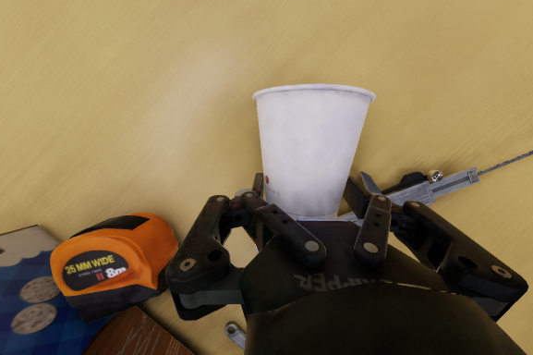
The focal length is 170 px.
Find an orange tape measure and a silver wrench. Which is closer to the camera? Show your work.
Orange tape measure: pixel (106, 259), depth ≈ 13.9 cm
Silver wrench: pixel (239, 331), depth ≈ 19.6 cm
Comparison: 13.9 < 19.6
Closer: orange tape measure
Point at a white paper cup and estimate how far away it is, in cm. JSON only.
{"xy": [319, 139], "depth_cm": 10.9}
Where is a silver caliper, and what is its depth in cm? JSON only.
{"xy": [413, 189], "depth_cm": 17.5}
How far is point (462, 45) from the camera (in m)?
0.177
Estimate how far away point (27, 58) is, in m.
0.173
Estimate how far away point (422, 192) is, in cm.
17.5
